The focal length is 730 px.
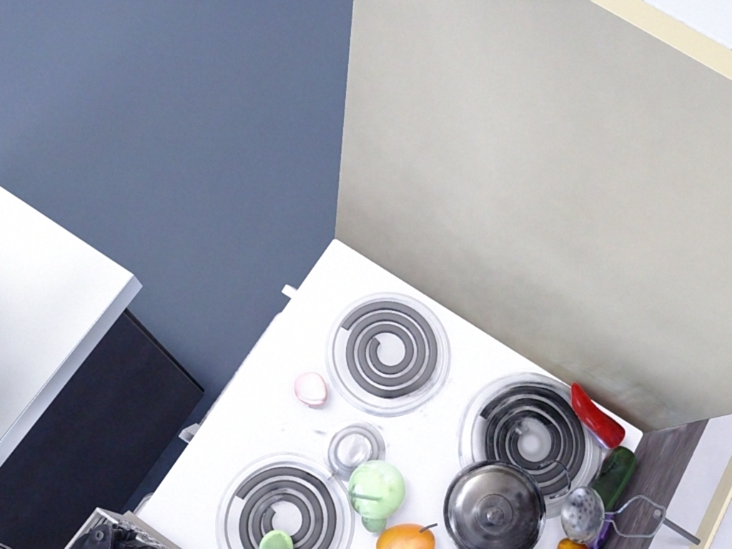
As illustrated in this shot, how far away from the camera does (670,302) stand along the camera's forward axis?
494 millimetres

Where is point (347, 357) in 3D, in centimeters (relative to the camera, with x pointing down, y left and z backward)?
(8.3, 1.9, -73.2)

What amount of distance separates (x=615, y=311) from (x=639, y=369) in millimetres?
93

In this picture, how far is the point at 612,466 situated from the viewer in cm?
69.9

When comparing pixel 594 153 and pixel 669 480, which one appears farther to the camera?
pixel 669 480

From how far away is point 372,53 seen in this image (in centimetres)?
44.7

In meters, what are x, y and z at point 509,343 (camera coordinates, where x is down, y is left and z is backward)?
(0.070, -0.146, -0.747)

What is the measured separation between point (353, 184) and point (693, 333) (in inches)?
11.53

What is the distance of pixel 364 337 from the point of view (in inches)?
29.10

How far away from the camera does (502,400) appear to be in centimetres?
72.9

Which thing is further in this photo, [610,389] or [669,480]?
[610,389]

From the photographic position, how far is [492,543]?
0.65 m

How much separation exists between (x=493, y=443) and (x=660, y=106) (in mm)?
444

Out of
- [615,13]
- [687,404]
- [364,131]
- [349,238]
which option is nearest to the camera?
[615,13]

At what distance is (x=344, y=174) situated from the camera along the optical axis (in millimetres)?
626

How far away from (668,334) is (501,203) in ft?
0.52

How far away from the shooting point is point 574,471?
0.71m

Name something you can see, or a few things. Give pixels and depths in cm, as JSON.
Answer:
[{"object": "silver skimmer ladle", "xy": [587, 506], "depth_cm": 66.0}, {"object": "metal pot", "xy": [541, 498], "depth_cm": 65.9}, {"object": "pale green toy vegetable", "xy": [367, 494], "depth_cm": 65.6}, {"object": "red toy chili pepper", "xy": [596, 420], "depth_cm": 70.4}]
